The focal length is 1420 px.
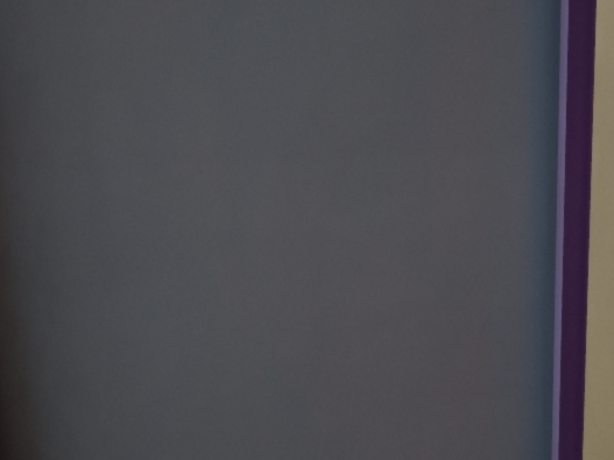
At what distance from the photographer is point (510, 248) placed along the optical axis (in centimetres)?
4.0

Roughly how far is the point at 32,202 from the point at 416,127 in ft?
0.04

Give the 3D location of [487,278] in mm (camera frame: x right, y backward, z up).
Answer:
(5, -40, -1)

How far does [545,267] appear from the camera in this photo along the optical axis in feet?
0.13

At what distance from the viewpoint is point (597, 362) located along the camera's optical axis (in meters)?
0.27

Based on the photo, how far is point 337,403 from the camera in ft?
0.14

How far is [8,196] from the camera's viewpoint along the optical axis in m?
0.04

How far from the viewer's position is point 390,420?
1.64 inches

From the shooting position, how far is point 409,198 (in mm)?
39

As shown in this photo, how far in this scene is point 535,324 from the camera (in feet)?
0.13

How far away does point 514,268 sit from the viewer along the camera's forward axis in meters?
0.04

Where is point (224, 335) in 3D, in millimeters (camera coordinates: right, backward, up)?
(-2, -40, -3)

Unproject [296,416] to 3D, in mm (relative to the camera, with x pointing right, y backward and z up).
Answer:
(0, -41, -5)
